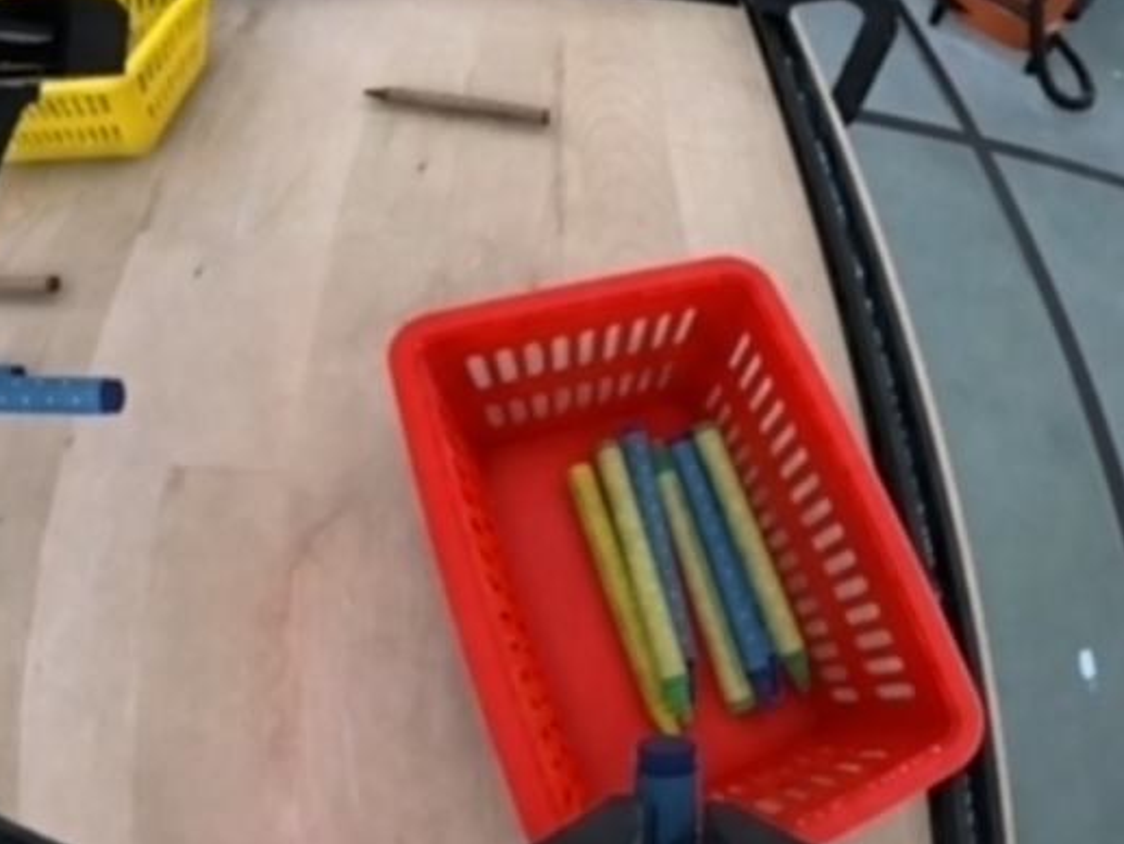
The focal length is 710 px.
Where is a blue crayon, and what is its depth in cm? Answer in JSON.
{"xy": [742, 640], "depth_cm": 20.0}
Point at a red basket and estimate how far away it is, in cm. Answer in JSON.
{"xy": [492, 514], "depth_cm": 21.9}
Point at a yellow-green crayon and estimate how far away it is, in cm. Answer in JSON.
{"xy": [668, 668], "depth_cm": 19.1}
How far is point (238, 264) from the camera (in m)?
0.250
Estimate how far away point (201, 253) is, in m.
0.249
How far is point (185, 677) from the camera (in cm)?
17.6
